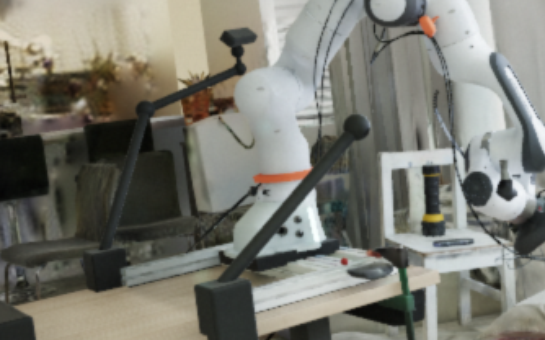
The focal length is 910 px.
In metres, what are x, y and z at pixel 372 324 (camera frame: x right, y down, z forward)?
(0.303, 0.464, 2.754)

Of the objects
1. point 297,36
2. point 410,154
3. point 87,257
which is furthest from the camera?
point 410,154

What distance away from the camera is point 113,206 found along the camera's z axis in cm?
215.9

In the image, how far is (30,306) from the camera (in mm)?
1984

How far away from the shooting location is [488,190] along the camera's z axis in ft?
5.920

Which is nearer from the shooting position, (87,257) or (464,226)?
(87,257)

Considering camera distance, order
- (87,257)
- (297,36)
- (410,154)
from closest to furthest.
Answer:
(297,36), (87,257), (410,154)

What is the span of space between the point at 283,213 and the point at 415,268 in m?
0.388

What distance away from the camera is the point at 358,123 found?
66.12 inches

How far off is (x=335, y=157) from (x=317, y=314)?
0.290 metres

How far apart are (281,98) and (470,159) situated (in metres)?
0.411

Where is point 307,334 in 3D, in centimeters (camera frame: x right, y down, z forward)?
(7.7, 35.6, 199.6)

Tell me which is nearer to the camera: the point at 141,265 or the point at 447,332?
the point at 141,265

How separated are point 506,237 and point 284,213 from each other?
1300 millimetres

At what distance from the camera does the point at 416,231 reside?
264.4 cm

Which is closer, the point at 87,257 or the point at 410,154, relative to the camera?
the point at 87,257

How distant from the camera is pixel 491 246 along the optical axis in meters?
2.405

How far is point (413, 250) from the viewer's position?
2.411 meters

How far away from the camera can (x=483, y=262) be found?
2.413 m

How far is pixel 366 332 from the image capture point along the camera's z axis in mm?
2750

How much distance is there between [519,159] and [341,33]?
1.442ft

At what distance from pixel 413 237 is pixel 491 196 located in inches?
30.83

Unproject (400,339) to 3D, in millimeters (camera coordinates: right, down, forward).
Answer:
(371, 488, 2645)
